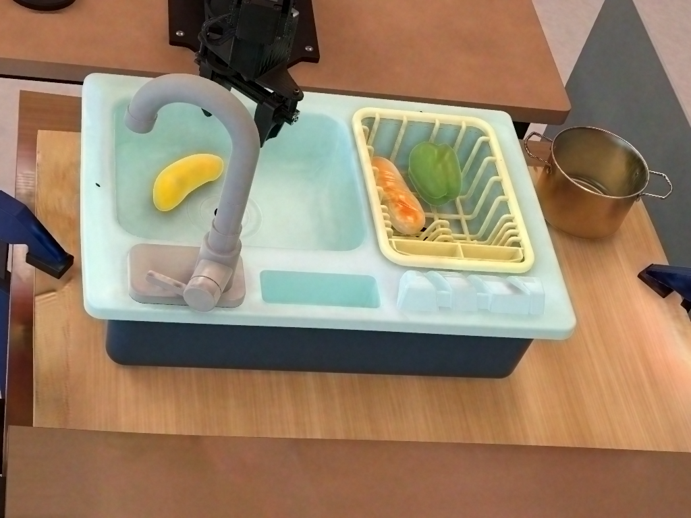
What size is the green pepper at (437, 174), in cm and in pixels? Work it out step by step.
Real size: about 5.7 cm
Opposite edges: (422, 142), (449, 200)
Size in pixels = sqrt((449 - 422)^2 + (200 - 142)^2) = 64 px
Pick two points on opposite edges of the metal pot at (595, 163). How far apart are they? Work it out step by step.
Real size: about 10.7 cm
Opposite edges: (588, 126), (614, 233)
Size in pixels = sqrt((614 - 588)^2 + (233 - 126)^2) = 110 px
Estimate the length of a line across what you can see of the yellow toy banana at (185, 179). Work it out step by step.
Real size: about 2.8 cm
Opposite edges: (174, 162), (193, 190)
Size in pixels = sqrt((193 - 174)^2 + (190 - 162)^2) = 34 px
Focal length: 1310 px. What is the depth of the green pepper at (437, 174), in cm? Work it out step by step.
Depth = focal length * real size / size in pixels = 1310 * 5.7 / 64 = 116.7 cm
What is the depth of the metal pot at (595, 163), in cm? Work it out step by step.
Depth = focal length * real size / size in pixels = 1310 * 10.7 / 110 = 127.4 cm
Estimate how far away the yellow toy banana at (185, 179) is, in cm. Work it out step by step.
Depth = focal length * real size / size in pixels = 1310 * 2.8 / 34 = 107.9 cm
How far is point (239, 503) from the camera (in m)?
0.868
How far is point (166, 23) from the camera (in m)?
1.368
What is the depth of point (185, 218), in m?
1.105
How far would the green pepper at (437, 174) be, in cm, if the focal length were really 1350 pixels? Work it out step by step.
Depth = focal length * real size / size in pixels = 1350 * 5.7 / 64 = 120.2 cm
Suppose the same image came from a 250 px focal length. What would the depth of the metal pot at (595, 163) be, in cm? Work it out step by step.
Depth = focal length * real size / size in pixels = 250 * 10.7 / 110 = 24.3 cm
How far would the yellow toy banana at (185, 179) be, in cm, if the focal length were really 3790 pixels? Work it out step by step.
Depth = focal length * real size / size in pixels = 3790 * 2.8 / 34 = 312.1 cm
